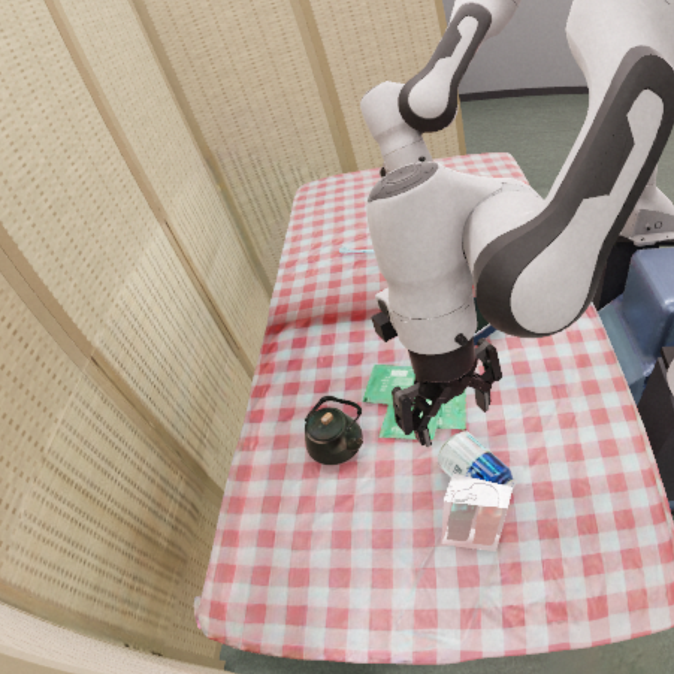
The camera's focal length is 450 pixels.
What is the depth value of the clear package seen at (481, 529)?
506 mm
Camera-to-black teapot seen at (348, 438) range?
699 mm
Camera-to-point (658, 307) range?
765 mm
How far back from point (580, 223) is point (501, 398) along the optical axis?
449 mm
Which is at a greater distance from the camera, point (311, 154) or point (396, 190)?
point (311, 154)
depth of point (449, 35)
624 mm
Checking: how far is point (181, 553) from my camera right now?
1026 mm
